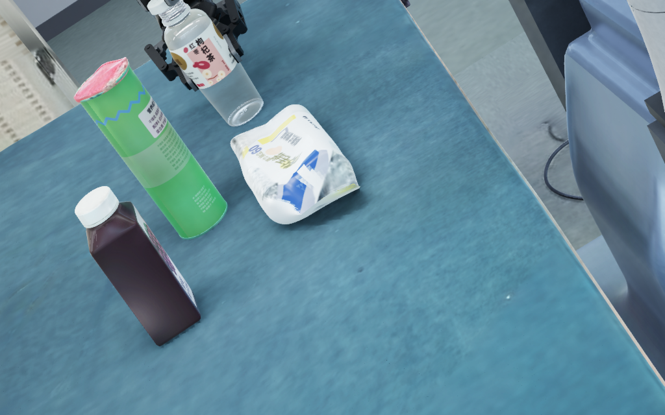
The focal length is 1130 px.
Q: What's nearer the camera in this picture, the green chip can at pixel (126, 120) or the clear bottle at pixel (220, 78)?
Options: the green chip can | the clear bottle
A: the green chip can
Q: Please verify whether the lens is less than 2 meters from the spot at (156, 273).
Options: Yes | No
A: Yes
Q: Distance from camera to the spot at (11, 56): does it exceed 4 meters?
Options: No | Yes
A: No
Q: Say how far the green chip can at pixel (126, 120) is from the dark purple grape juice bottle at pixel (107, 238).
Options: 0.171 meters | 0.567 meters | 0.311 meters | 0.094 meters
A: 0.171 meters
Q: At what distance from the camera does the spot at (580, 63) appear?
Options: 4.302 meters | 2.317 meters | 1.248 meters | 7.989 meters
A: 1.248 meters
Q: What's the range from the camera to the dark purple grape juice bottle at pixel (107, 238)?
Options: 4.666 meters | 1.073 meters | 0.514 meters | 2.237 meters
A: 1.073 meters
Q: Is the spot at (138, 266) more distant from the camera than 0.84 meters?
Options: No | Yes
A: Yes
